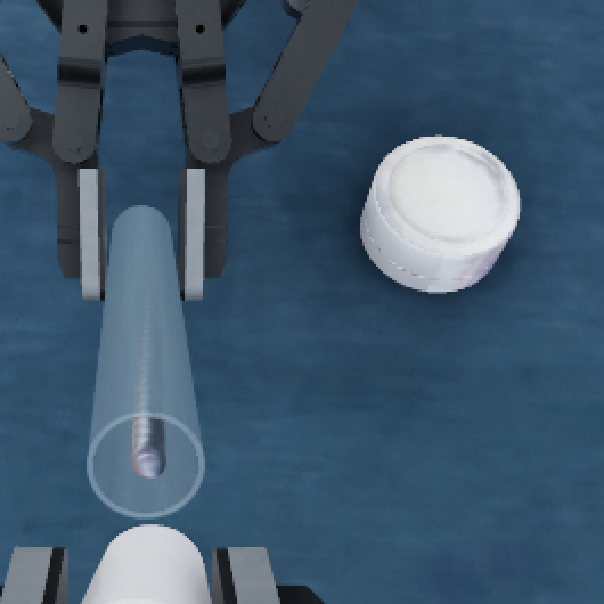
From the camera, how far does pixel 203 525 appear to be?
38.2cm

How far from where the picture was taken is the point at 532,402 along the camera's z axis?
42.7 centimetres

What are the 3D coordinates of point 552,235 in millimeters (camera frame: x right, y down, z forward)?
(106, -28, 467)

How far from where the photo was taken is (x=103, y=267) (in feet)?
0.94

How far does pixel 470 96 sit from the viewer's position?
499 millimetres

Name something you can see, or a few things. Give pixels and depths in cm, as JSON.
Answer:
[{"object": "clear tube", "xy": [147, 388], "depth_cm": 18.9}, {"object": "white round lid", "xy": [413, 229], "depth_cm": 42.1}]

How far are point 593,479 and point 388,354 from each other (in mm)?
90

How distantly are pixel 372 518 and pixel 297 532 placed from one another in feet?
0.10

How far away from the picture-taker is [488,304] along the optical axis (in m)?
0.45

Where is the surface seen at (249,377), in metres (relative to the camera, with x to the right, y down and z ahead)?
(-0.022, 0.030, 0.415)

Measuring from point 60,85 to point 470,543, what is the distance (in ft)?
0.75

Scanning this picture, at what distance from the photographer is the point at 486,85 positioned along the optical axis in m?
0.50

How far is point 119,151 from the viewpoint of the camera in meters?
0.46

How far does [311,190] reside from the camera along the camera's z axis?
0.46 meters
